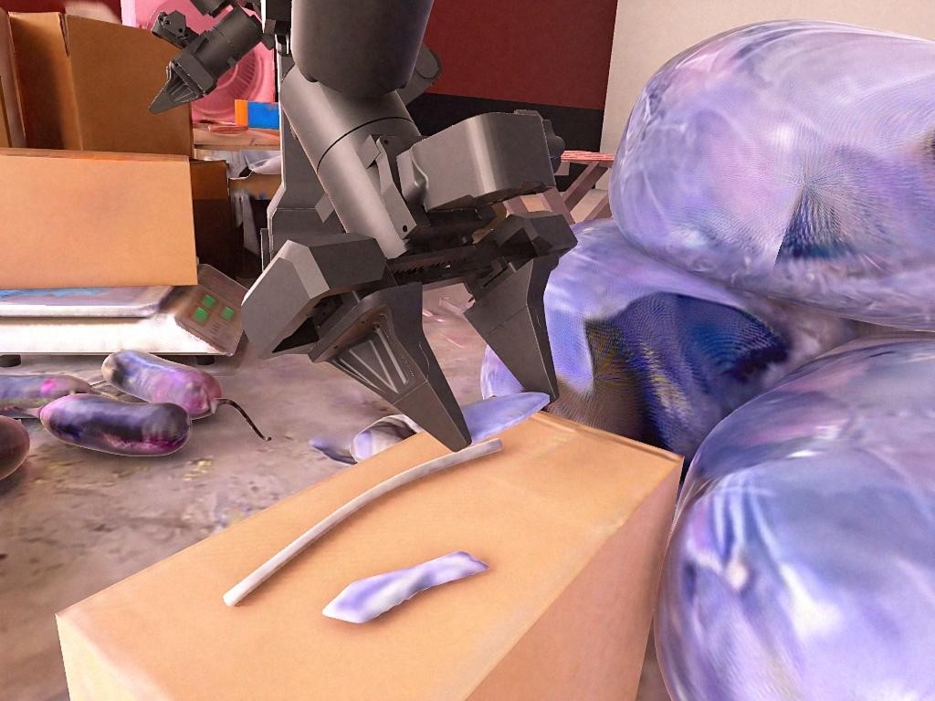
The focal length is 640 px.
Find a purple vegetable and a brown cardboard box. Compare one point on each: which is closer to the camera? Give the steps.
Purple vegetable: at (137, 432), depth ≈ 61.8 cm
Brown cardboard box: at (132, 230), depth ≈ 86.3 cm
Depths: 61.8 < 86.3
Answer: purple vegetable
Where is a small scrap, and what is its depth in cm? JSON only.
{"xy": [497, 420], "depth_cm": 29.7}
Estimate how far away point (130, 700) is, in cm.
18.8
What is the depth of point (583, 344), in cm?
56.8
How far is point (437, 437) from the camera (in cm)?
28.6
